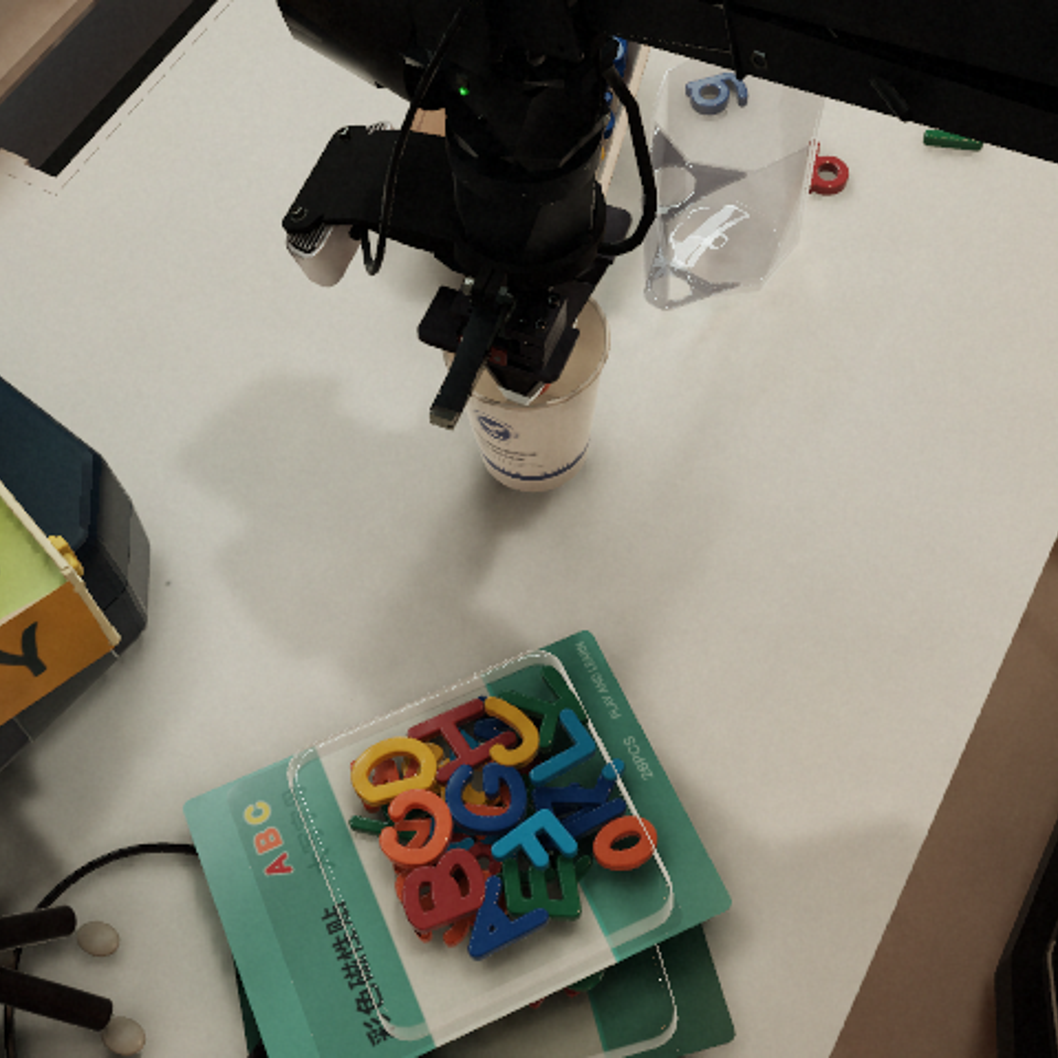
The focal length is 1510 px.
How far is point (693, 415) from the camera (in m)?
0.738
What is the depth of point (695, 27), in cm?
41.3
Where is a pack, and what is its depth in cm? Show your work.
Location: (366, 871)
Edge pixels: (235, 958), (661, 766)
Apparent span = √((661 − 235)² + (958 − 766)²) = 467 px
Real span ≈ 18.7 cm
Depth = focal length × real span / apparent span = 1510 × 18.7 / 467 = 60.5 cm
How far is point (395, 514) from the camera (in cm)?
71.8
